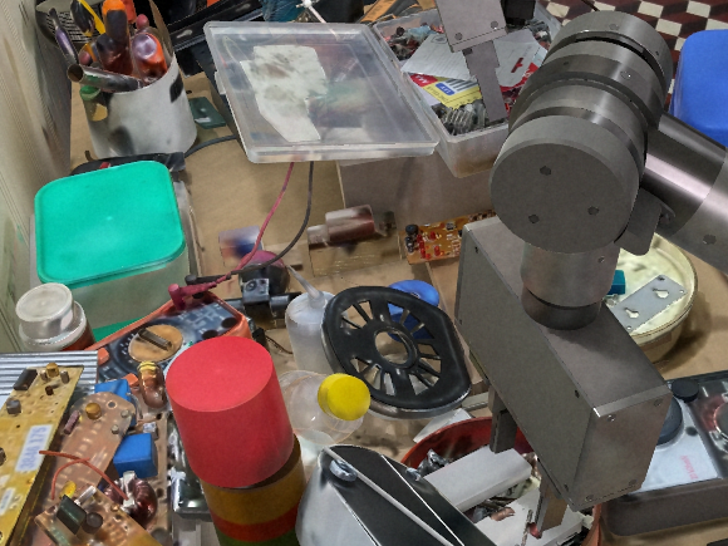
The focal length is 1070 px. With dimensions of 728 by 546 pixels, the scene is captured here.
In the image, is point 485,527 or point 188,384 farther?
point 485,527

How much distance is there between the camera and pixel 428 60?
102.3cm

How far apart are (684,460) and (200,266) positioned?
0.48 m

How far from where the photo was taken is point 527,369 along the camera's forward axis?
0.58 meters

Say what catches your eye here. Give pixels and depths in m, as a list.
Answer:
- electrical component (334, 242): 0.989 m
- black fan motor cover (438, 402): 0.832 m
- clear plastic box (365, 102): 0.987 m

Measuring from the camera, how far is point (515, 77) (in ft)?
3.23

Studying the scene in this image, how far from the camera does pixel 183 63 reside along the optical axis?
4.109 ft

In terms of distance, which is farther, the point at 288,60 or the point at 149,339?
the point at 288,60

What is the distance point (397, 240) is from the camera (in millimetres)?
990

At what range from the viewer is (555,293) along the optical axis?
0.54 meters

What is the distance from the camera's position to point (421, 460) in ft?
2.55

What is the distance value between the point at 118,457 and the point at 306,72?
1.578 ft

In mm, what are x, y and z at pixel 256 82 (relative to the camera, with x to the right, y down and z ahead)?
(-99, -176, 989)

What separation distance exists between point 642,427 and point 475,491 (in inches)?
8.63

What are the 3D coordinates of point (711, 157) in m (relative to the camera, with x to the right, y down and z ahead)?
(0.139, -0.046, 0.429)

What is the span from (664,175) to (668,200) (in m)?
0.01

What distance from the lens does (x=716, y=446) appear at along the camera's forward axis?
75.2 centimetres

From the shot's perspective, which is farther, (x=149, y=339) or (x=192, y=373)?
(x=149, y=339)
